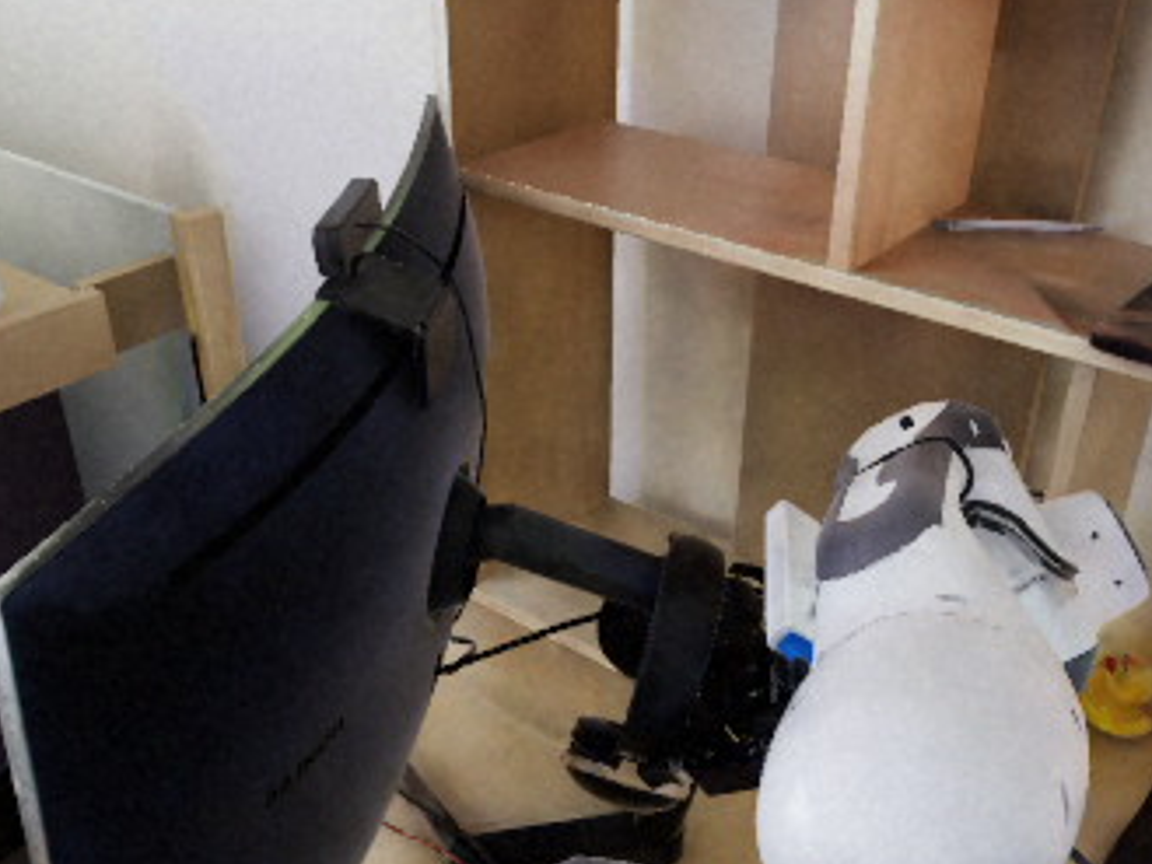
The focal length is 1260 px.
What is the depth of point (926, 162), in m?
1.010
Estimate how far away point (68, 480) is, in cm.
209.9
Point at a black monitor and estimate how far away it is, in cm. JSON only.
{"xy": [239, 550], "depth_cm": 61.3}
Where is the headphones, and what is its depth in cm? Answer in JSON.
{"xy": [670, 648], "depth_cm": 87.9}
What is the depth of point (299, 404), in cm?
67.6
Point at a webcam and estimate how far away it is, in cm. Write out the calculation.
Position in the image: (397, 288)
Endpoints: (326, 212), (444, 381)
Span in pixels = sqrt((444 - 326)**2 + (381 - 212)**2) = 206 px
Actual span ~ 12.5 cm
Depth = focal length * actual span / span in pixels = 1260 * 12.5 / 206 = 76.5 cm
